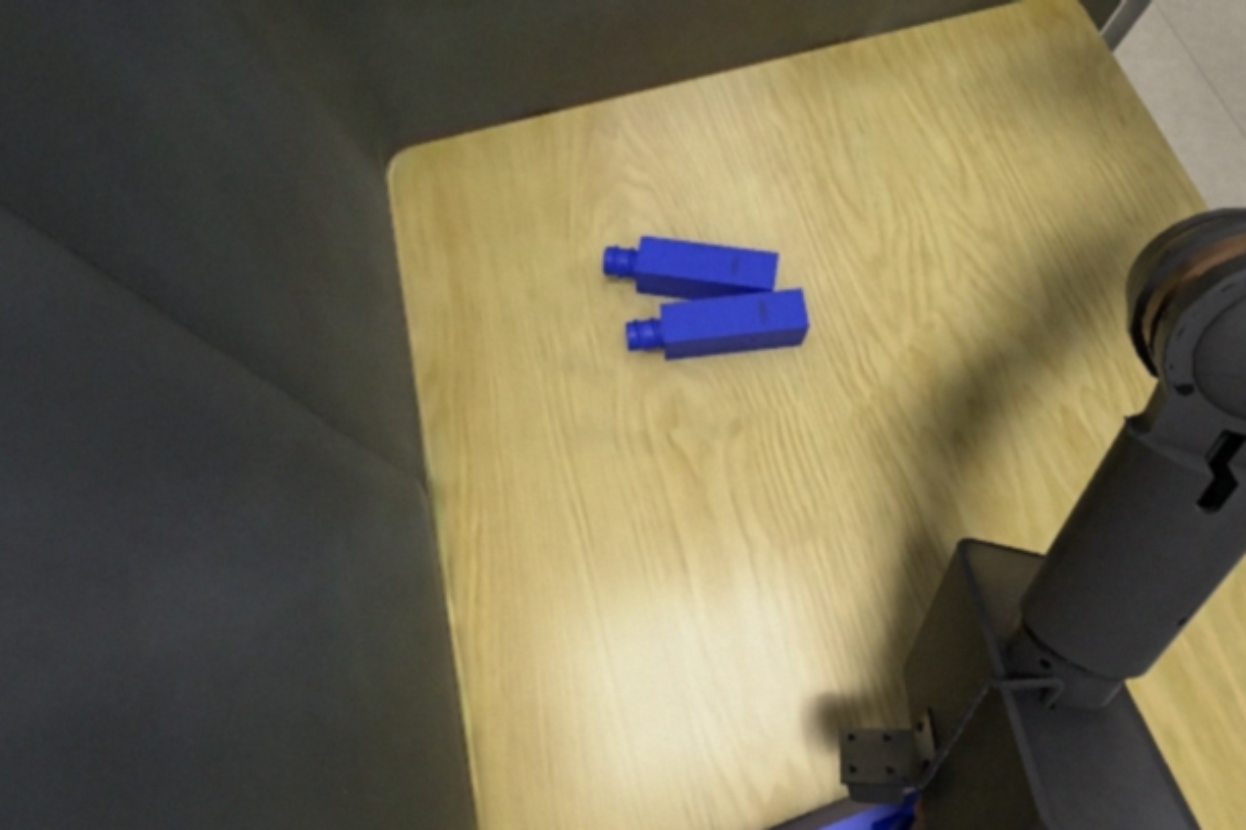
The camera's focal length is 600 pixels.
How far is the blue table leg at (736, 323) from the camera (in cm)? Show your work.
Real span ≈ 12.3 cm
Edge pixels: (626, 336), (807, 316)
Span in pixels = sqrt((807 - 626)^2 + (336 - 316)^2) = 182 px
Depth = focal length * real span / span in pixels = 600 * 12.3 / 182 = 40.5 cm
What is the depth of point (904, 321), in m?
0.43
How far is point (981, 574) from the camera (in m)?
0.27
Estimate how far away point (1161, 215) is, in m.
0.44
